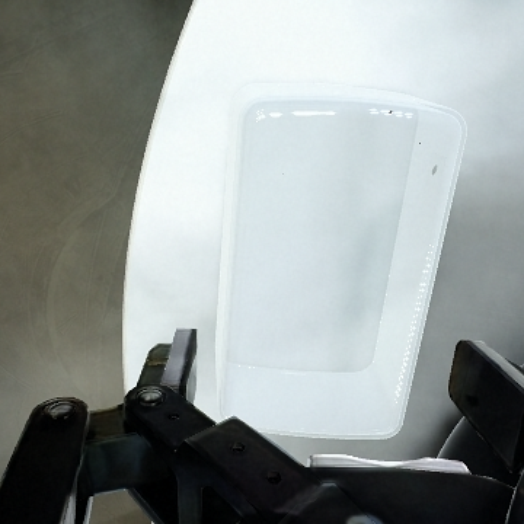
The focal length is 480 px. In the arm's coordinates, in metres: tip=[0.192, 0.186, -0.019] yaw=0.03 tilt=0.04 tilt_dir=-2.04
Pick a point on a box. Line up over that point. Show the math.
Box: at (348, 173)
Spot straight below the gripper: (312, 324)
Gap right in the picture ≈ 0.007 m
Gap up in the picture ≈ 0.058 m
Picture right, in the arm's axes = (cos(yaw), sin(yaw)) = (cos(0.03), sin(0.03)) = (1.000, 0.030)
Picture up, in the arm's axes = (-sin(yaw), cos(yaw)) = (-0.030, 1.000)
Move = gap right × picture right + gap up × picture up = 0.007 × (1.000, 0.030) + 0.058 × (-0.030, 1.000) = (0.005, 0.058) m
Goal = tip + move = (0.192, 0.186) + (0.005, 0.058) = (0.197, 0.244) m
Distance to move = √(0.005² + 0.058²) = 0.058 m
Already lined up (within 0.02 m)? 0.058 ≥ 0.02, so no
